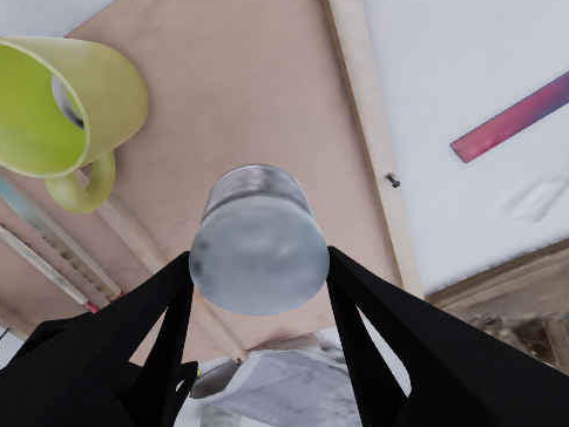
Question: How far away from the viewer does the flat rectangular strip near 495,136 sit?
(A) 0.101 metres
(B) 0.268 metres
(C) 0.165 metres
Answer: B

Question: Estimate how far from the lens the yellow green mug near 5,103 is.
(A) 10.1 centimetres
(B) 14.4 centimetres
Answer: B

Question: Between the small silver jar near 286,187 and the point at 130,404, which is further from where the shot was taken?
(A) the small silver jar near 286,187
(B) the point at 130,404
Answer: A

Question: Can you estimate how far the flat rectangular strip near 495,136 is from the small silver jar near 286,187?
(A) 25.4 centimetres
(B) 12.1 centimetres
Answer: A

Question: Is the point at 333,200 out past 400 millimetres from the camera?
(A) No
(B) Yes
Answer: A

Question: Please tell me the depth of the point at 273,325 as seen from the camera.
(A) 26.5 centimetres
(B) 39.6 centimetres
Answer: B

